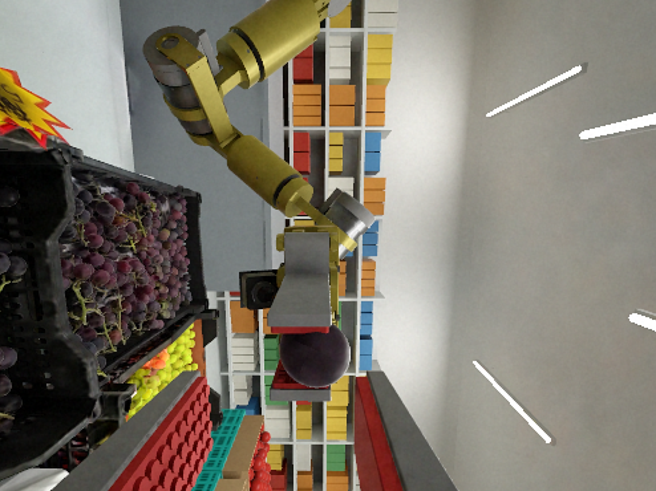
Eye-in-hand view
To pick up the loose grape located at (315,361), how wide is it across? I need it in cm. About 2.5 cm.
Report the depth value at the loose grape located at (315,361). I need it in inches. Roughly 4.5 in from the viewpoint.
